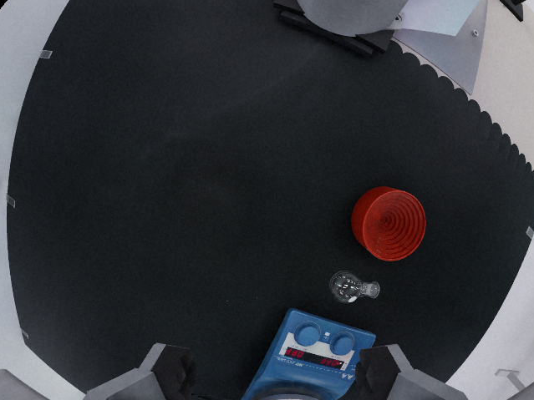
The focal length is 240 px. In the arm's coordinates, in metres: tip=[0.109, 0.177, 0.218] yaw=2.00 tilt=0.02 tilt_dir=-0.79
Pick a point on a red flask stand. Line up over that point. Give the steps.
Red flask stand: pixel (378, 223)
Where the gripper would land: (280, 219)
Offset right in the picture ~ 0.140 m
Offset up in the picture ~ -0.002 m
Picture right, in the arm's axes = (cos(yaw), sin(yaw)) = (cos(2.00), sin(2.00)) = (-0.416, 0.909)
Picture up, in the arm's axes = (-sin(yaw), cos(yaw)) = (-0.909, -0.416)
Move = offset right * picture right + offset up * picture up = 0.140 * (-0.416, 0.909) + (-0.002) * (-0.909, -0.416) = (-0.056, 0.128) m
Target = tip + move = (0.109, 0.177) + (-0.056, 0.128) = (0.053, 0.305) m
Distance to move = sqrt((-0.056)**2 + 0.128**2) = 0.140 m
Lined up already (within 0.02 m)? 0.140 >= 0.02, so no
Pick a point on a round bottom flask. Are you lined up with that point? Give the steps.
Round bottom flask: pixel (339, 282)
Where the gripper would land: (280, 219)
Offset right in the picture ~ 0.081 m
Offset up in the picture ~ -0.079 m
Picture right, in the arm's axes = (cos(yaw), sin(yaw)) = (cos(2.00), sin(2.00)) = (-0.416, 0.909)
Picture up, in the arm's axes = (-sin(yaw), cos(yaw)) = (-0.909, -0.416)
Move = offset right * picture right + offset up * picture up = 0.081 * (-0.416, 0.909) + (-0.079) * (-0.909, -0.416) = (0.038, 0.106) m
Target = tip + move = (0.109, 0.177) + (0.038, 0.106) = (0.147, 0.283) m
Distance to move = sqrt(0.038**2 + 0.106**2) = 0.113 m
Lined up (within 0.02 m)? 0.113 >= 0.02, so no
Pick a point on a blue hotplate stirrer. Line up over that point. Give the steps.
Blue hotplate stirrer: pixel (307, 356)
Where the gripper would land: (280, 219)
Offset right in the picture ~ 0.045 m
Offset up in the picture ~ -0.207 m
Picture right, in the arm's axes = (cos(yaw), sin(yaw)) = (cos(2.00), sin(2.00)) = (-0.416, 0.909)
Picture up, in the arm's axes = (-sin(yaw), cos(yaw)) = (-0.909, -0.416)
Move = offset right * picture right + offset up * picture up = 0.045 * (-0.416, 0.909) + (-0.207) * (-0.909, -0.416) = (0.169, 0.127) m
Target = tip + move = (0.109, 0.177) + (0.169, 0.127) = (0.278, 0.304) m
Distance to move = sqrt(0.169**2 + 0.127**2) = 0.211 m
Lined up already (within 0.02 m)? 0.211 >= 0.02, so no
